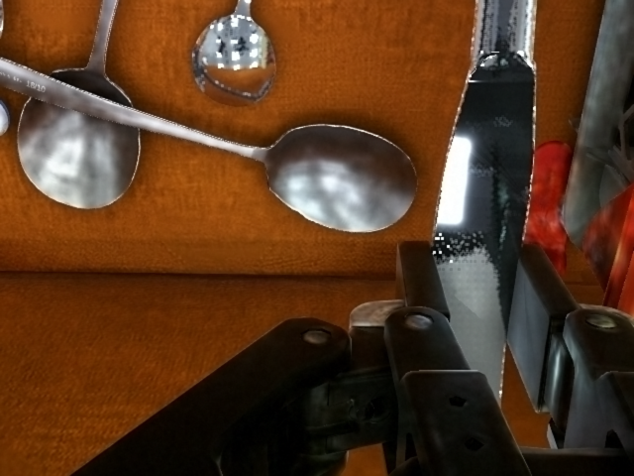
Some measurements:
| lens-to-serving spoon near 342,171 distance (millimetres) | 386 |
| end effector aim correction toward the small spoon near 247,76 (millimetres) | 75 to the left, 14 up |
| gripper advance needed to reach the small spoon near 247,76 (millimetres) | 198 |
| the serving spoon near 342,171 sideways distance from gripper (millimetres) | 27 to the left |
